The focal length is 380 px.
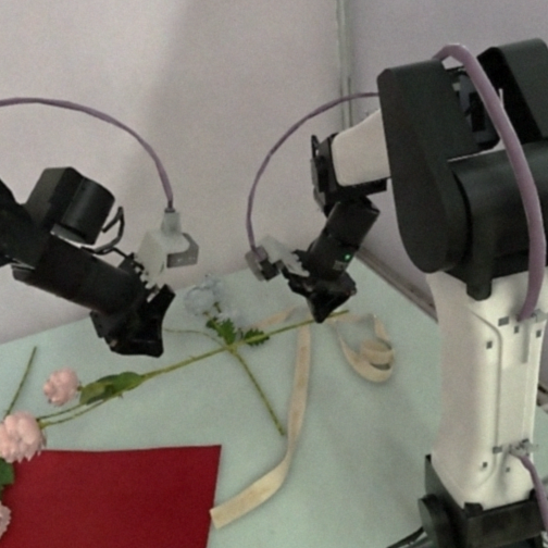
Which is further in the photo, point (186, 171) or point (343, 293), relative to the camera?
point (186, 171)

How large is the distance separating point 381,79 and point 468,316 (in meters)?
0.153

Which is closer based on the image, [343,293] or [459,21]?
[343,293]

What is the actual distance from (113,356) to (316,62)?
2.539 ft

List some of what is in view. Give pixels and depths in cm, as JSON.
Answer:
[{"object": "pink flower", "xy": [11, 435], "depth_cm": 43.2}, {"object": "grey-blue flower", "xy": [233, 316], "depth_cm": 73.0}, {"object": "cream ribbon", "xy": [239, 506], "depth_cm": 46.1}]

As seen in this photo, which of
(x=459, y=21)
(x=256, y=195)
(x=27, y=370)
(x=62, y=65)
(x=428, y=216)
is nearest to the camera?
(x=428, y=216)

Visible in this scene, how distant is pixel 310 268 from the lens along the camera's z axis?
1.702ft

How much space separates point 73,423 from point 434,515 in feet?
1.900

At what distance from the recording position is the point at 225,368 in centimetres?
68.8

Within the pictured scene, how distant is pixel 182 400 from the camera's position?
0.636m

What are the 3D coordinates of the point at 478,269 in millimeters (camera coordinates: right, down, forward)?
(111, -2, 205)

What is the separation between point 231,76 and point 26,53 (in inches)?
14.75

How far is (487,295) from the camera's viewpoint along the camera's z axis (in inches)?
8.36

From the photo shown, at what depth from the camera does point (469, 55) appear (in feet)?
0.648

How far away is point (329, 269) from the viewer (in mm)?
510

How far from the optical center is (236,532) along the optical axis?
1.449 feet

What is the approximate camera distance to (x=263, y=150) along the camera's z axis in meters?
0.909

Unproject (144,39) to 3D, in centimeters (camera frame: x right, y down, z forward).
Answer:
(-24.8, -44.6, 74.1)
